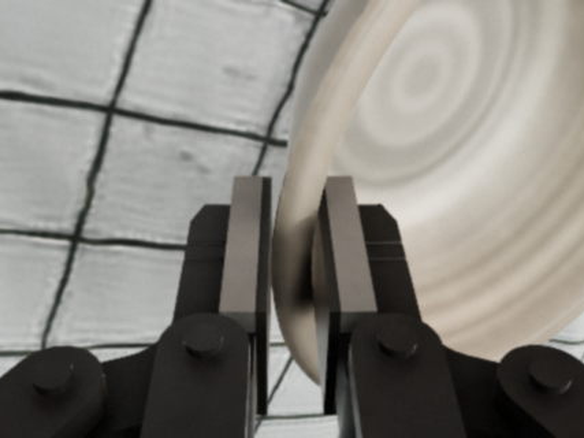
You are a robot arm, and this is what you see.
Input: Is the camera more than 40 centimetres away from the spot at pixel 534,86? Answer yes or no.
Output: no
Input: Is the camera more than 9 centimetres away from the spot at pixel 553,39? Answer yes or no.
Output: yes
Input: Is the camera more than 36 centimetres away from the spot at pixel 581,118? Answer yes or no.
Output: no
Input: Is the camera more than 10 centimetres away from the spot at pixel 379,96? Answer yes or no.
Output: yes
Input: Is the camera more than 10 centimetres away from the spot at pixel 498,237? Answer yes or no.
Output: yes
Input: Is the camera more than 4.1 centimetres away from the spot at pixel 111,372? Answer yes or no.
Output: yes
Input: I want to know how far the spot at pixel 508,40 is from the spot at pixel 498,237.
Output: 5.2 centimetres
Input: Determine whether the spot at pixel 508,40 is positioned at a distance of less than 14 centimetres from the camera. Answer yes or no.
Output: no
